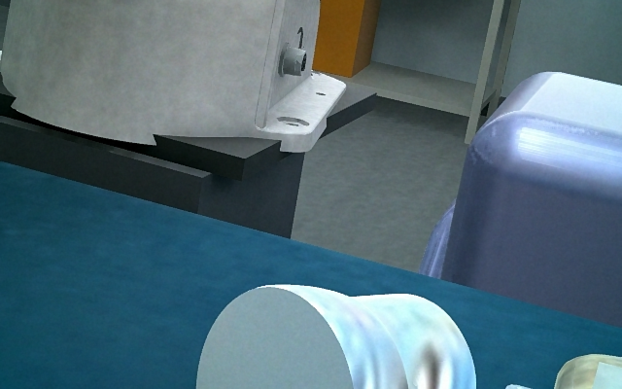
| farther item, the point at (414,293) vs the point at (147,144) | The point at (147,144). |
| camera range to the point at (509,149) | 24.4 inches. |
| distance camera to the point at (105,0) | 21.5 inches. |
